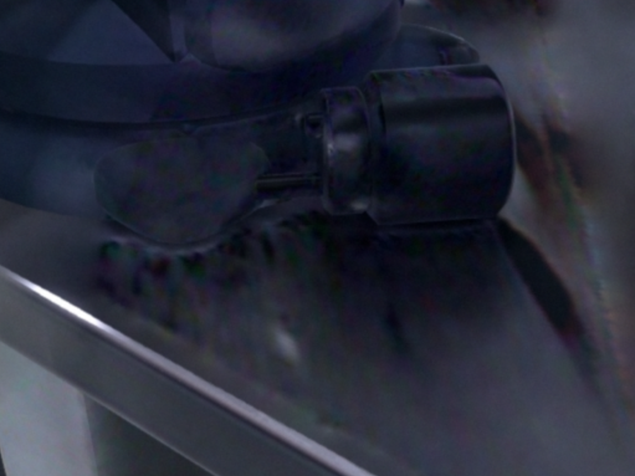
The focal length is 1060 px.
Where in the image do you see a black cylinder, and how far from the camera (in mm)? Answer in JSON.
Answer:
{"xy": [438, 158], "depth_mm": 328}

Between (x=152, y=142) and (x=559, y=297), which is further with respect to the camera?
(x=152, y=142)

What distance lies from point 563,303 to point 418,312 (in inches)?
1.72

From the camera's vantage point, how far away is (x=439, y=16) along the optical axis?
0.516 meters

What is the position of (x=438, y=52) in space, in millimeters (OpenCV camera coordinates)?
(47, -73, 419)

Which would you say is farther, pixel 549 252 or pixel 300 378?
pixel 549 252

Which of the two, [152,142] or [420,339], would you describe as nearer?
[420,339]

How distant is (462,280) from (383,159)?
0.148 ft

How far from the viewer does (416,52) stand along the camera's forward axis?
41.7cm

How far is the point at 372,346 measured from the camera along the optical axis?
0.307 m

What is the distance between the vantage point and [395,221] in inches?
13.62

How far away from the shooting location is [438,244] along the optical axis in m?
0.351

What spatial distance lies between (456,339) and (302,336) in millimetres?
44

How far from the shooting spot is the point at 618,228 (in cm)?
35.8

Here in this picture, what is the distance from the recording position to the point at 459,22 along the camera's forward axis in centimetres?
50.9

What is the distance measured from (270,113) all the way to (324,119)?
41 mm

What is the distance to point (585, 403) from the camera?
0.287m

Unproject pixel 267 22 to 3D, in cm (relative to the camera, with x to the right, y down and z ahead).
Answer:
(-1.6, -6.9, 33.8)
